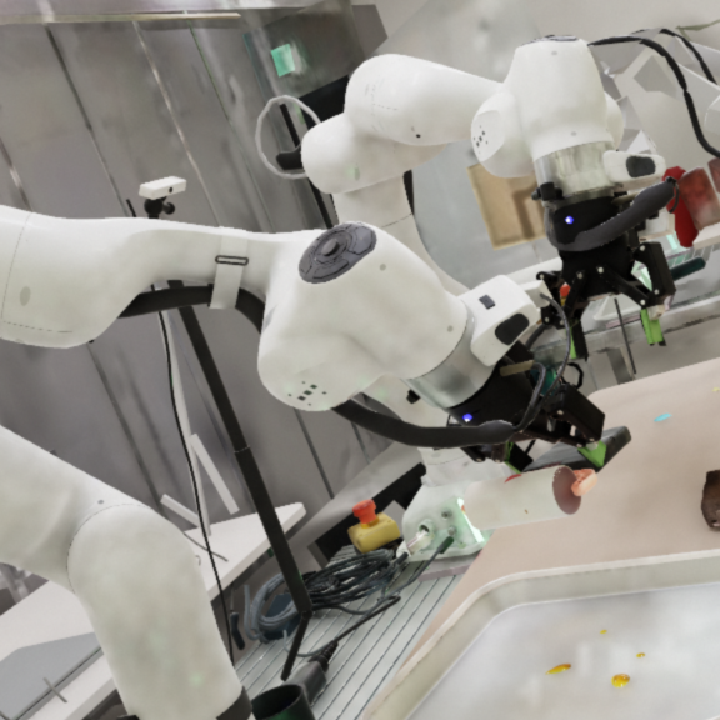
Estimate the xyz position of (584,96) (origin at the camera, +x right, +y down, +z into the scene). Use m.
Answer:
(0.233, -0.273, 1.219)

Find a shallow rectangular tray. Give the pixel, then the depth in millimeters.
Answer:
(485, 679), 1076 millimeters

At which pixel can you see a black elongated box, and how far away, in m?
(313, 678), 1.554 m

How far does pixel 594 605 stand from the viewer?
1.141 m

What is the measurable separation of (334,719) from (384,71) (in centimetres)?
83.0

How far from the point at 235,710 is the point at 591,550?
42.8cm

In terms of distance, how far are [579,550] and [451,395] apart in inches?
14.90

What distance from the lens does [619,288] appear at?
121.7cm

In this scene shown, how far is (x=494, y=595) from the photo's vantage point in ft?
3.990

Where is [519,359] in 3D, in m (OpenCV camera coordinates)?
(0.146, -0.001, 1.074)

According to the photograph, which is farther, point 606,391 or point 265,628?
point 606,391

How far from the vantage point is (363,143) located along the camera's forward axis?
1.622 metres

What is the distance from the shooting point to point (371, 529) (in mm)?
1979

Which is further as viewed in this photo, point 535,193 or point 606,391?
point 606,391

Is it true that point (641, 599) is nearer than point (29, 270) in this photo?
No

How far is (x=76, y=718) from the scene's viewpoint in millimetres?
1553

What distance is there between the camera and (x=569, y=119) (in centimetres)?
121.9

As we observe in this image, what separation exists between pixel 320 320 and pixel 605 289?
400mm

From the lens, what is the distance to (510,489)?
1060 millimetres
